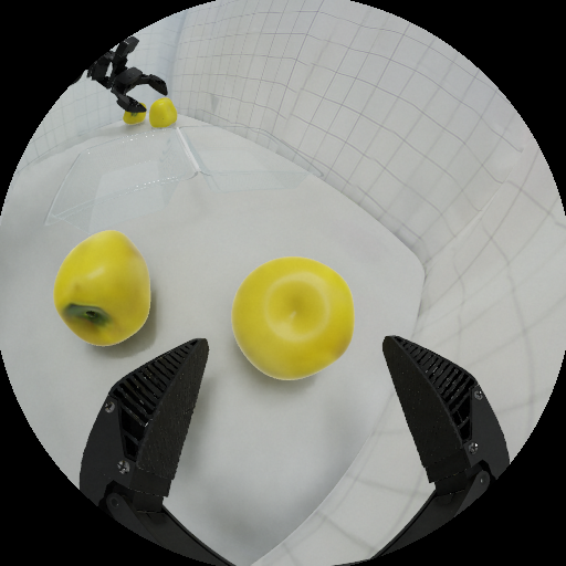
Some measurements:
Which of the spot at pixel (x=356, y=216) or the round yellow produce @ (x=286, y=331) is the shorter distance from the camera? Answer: the round yellow produce @ (x=286, y=331)
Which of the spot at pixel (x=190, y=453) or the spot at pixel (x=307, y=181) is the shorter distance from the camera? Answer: the spot at pixel (x=190, y=453)
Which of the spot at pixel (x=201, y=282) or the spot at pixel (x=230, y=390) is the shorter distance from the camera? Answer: the spot at pixel (x=230, y=390)
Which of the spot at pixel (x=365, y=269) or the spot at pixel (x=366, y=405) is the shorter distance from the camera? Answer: the spot at pixel (x=366, y=405)
